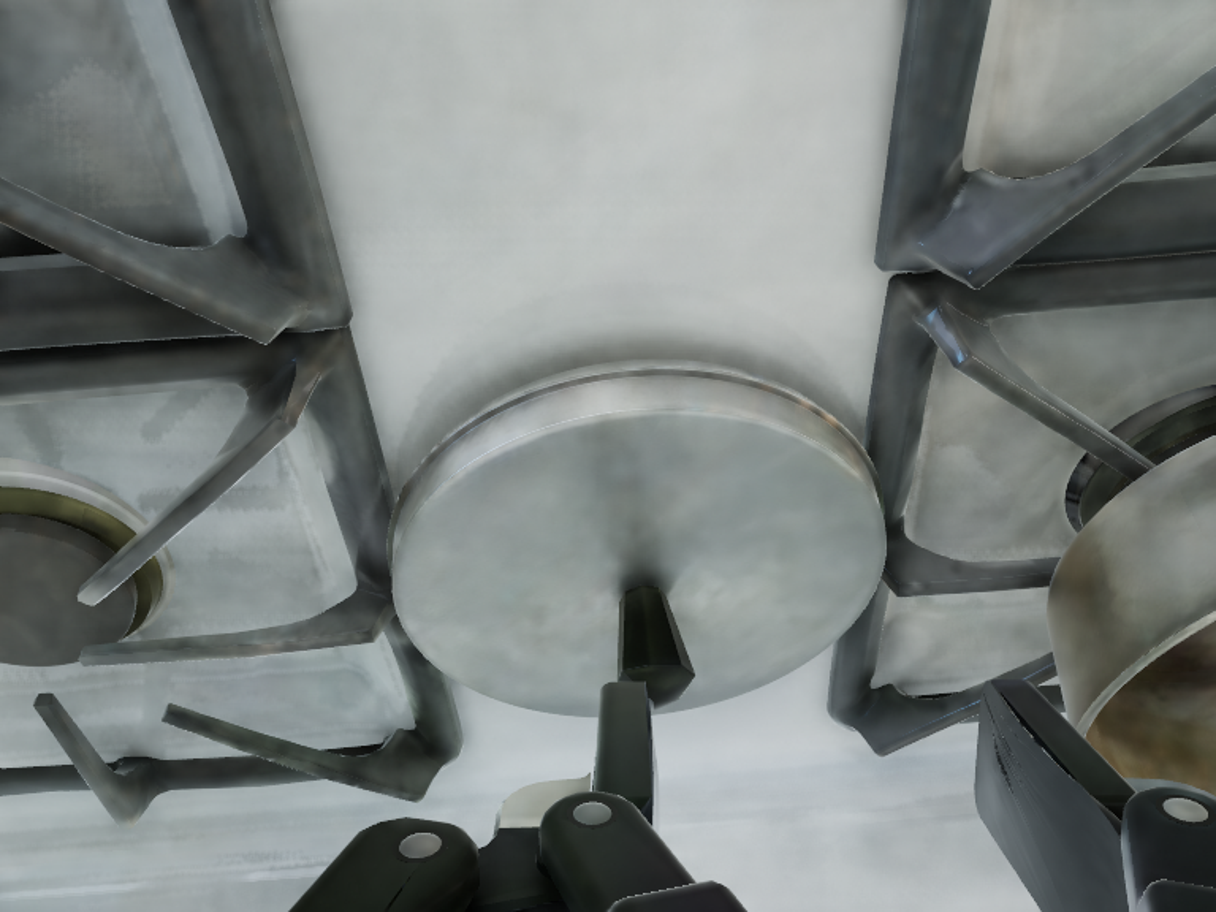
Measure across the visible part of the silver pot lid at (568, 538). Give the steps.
Physical size ≈ 14.8 cm
Endpoints: (386, 544), (886, 530)
Apparent size = √((886 − 386)² + (544 − 530)²) = 500 px
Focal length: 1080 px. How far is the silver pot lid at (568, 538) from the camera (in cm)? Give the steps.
Depth = focal length × physical size ÷ apparent size = 1080 × 14.8 ÷ 500 = 32.0 cm
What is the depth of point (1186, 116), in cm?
23.6
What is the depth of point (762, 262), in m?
0.286
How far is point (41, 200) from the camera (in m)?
0.242
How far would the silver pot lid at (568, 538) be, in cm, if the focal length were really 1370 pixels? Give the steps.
Depth = focal length × physical size ÷ apparent size = 1370 × 14.8 ÷ 500 = 40.6 cm
